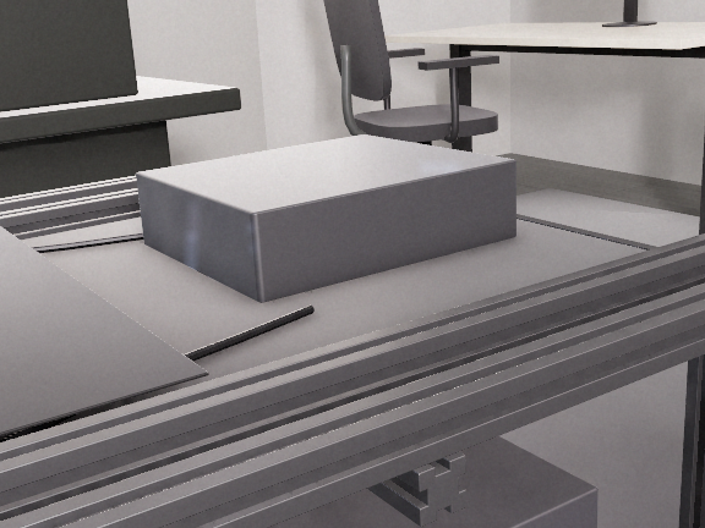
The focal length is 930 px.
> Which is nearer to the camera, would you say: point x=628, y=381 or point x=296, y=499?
point x=296, y=499
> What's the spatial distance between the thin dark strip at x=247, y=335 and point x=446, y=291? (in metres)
0.162
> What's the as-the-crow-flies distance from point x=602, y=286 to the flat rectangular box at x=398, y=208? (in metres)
0.186
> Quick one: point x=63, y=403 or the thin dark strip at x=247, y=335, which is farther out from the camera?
thin dark strip at x=247, y=335
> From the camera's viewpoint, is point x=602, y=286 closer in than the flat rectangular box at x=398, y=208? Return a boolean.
true
